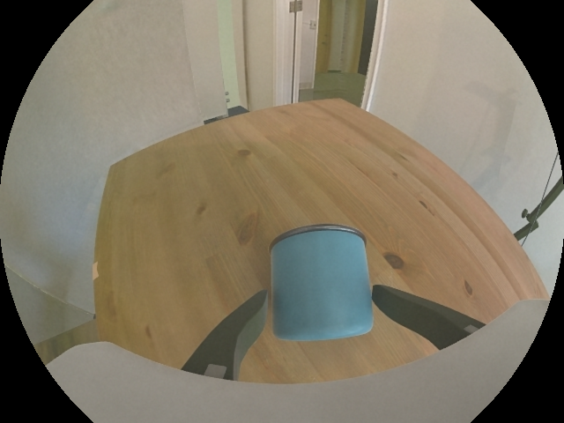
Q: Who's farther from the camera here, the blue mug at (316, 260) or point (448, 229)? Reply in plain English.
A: Of the blue mug at (316, 260) and point (448, 229), the more remote from the camera is point (448, 229).
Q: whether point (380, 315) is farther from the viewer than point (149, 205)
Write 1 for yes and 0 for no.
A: 0
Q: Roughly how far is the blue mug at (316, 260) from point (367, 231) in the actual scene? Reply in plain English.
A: The distance separating the blue mug at (316, 260) and point (367, 231) is roughly 144 mm.
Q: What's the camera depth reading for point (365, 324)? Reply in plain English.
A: The range from the camera to point (365, 324) is 106 mm.
